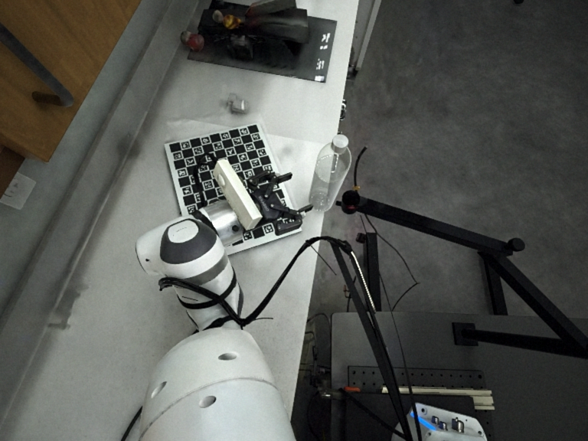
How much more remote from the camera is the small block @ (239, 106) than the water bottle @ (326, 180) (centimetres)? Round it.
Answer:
The small block @ (239, 106) sits 27 centimetres further back.
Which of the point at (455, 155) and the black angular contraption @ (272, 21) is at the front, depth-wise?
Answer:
Pretty sure it's the black angular contraption @ (272, 21).
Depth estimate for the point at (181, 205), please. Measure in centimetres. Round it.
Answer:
71 centimetres or so.
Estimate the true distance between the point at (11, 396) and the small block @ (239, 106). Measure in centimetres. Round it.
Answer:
~92 centimetres
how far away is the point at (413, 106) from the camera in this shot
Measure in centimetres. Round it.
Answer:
198 centimetres, roughly.
